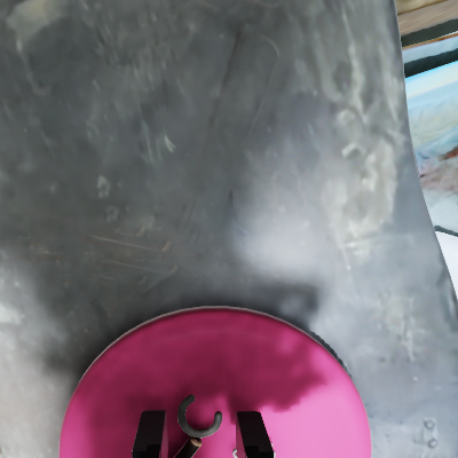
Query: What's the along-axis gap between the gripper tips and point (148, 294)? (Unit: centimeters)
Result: 1.9 centimeters
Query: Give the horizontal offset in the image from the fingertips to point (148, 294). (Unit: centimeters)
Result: 2.0 centimeters left
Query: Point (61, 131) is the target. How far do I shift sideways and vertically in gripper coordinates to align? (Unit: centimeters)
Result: 5.0 centimeters left, then 10.3 centimeters up
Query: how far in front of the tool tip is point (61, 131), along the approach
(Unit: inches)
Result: 0.7 inches
